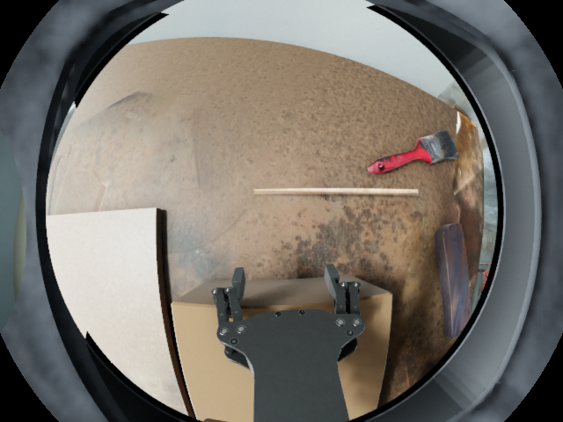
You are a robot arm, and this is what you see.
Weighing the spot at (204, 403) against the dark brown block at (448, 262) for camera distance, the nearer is the spot at (204, 403).
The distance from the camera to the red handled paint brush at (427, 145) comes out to 29.3 cm.
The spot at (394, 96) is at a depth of 32.0 cm.
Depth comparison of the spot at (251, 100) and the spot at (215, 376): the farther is the spot at (251, 100).
